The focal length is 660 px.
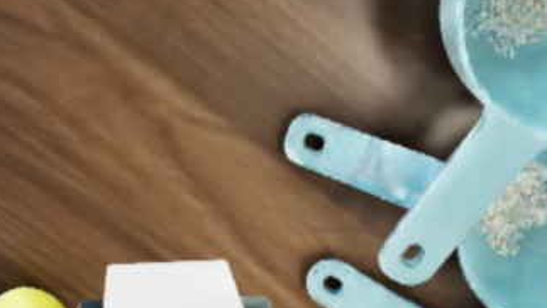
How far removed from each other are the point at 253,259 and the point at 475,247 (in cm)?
9.5

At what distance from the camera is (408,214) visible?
24.6 cm

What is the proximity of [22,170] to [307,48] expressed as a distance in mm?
132

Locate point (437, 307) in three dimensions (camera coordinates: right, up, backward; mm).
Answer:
(74, -70, -310)

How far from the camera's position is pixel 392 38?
28.0 cm

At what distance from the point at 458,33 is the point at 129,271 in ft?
0.459

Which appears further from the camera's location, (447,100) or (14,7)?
(447,100)

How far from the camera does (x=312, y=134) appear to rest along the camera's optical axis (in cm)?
28.6

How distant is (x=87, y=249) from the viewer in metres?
0.290

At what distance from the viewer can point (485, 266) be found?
0.293 metres

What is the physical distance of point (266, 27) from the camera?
0.899 feet

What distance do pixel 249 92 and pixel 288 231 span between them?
64mm

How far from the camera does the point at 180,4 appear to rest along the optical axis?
0.269 meters

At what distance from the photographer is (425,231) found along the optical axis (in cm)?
24.6

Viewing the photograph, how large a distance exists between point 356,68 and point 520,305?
0.121 meters

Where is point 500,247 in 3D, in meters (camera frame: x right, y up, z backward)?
(0.097, -0.041, -0.297)

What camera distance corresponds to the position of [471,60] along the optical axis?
27.4cm

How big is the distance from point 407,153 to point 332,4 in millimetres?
67

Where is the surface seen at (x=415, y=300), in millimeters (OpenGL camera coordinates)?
(64, -67, -308)
